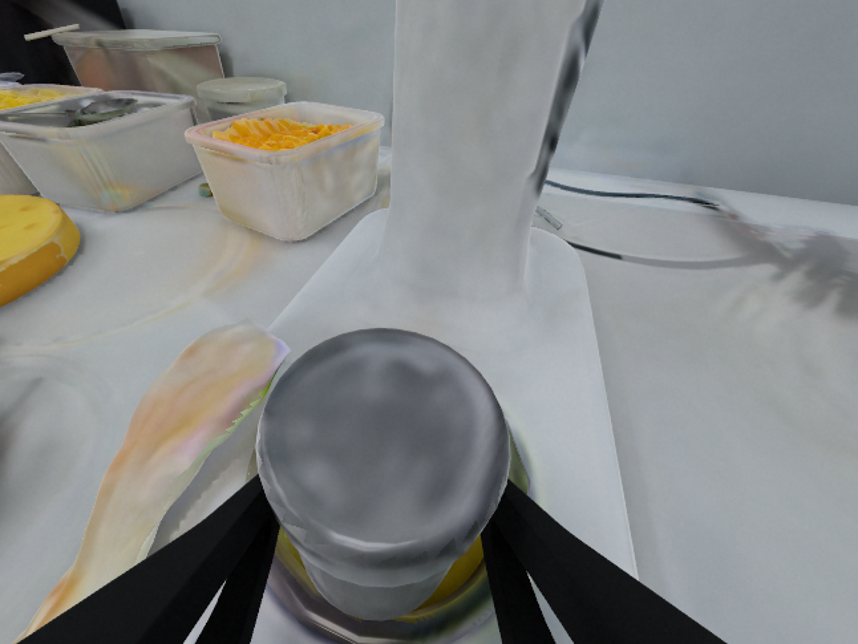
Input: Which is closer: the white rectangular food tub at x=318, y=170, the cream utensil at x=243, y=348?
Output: The cream utensil
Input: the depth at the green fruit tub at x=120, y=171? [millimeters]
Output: ~423 millimeters
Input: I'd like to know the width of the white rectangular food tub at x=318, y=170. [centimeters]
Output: ~21.6 centimeters
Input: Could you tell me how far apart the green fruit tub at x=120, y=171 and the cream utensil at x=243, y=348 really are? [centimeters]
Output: ~40.9 centimeters
